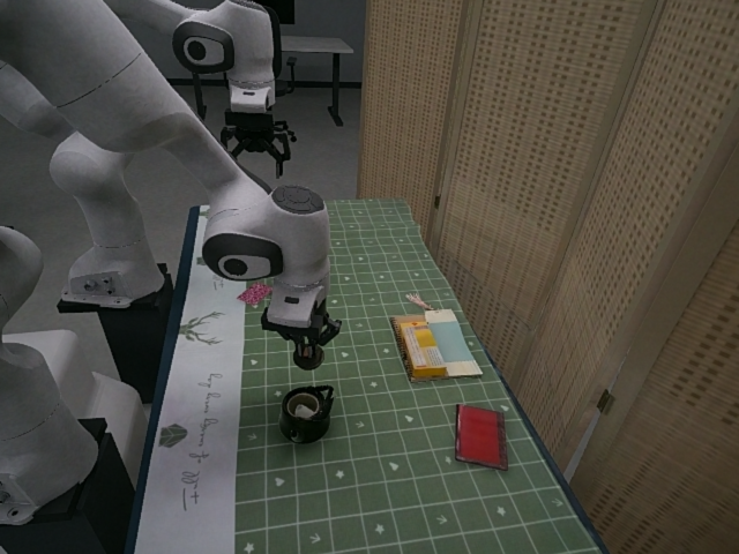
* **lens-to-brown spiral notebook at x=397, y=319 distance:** 110.2 cm.
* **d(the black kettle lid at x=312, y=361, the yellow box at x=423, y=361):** 24.4 cm.
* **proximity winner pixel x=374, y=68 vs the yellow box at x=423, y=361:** The yellow box at x=423, y=361.
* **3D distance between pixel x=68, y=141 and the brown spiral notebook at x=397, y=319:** 76.8 cm.
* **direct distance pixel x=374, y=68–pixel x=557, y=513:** 178.5 cm.
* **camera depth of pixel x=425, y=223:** 200.2 cm.
